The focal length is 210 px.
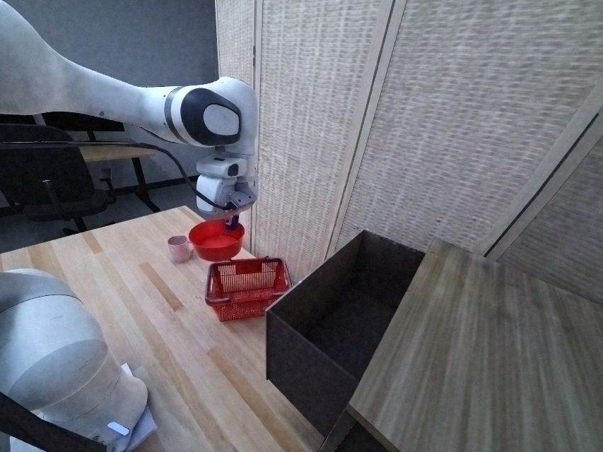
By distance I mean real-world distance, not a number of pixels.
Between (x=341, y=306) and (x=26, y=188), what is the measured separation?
2.214m

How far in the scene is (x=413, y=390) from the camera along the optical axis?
214 mm

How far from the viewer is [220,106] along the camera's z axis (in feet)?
1.153

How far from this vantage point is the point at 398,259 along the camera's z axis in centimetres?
51.4

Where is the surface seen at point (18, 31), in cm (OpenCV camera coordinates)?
(-25.2, -17.4, 19.2)

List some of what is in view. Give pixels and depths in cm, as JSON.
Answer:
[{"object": "red bowl", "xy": [209, 243], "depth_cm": 51.1}, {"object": "red shopping basket", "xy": [249, 263], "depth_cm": 82.8}, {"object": "pink cup", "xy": [179, 250], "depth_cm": 91.9}]

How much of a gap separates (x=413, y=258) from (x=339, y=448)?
369mm

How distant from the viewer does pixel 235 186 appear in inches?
18.49

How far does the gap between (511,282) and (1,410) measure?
68.8 centimetres

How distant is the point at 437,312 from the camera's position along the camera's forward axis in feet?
0.986

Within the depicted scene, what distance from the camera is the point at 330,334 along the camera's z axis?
1.621ft

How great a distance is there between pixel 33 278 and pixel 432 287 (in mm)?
630

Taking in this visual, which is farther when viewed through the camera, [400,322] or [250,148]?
[250,148]

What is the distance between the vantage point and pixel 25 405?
9.94 inches

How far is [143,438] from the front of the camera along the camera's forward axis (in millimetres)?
476

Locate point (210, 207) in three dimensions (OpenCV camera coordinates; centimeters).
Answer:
(-17.2, -3.4, 41.0)

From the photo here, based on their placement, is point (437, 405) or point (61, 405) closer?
point (437, 405)

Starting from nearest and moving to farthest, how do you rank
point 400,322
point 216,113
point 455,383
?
point 455,383 → point 400,322 → point 216,113
